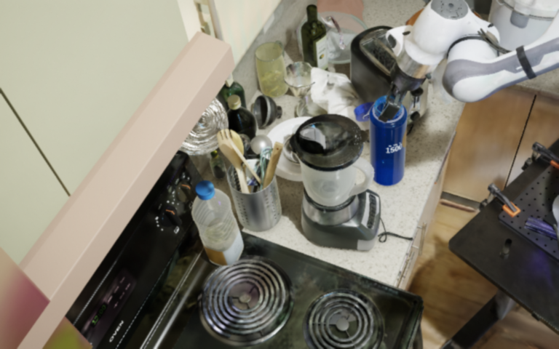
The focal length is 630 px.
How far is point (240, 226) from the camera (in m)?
1.630
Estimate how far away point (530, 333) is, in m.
2.259
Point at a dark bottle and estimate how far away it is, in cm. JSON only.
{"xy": [312, 52], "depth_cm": 185.8}
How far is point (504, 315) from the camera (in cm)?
221.5
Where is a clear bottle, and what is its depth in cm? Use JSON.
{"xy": [215, 208], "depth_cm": 137.8}
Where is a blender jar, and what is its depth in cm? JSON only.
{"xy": [334, 187], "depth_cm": 141.4}
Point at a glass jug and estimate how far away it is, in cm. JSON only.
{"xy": [270, 57], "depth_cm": 192.5}
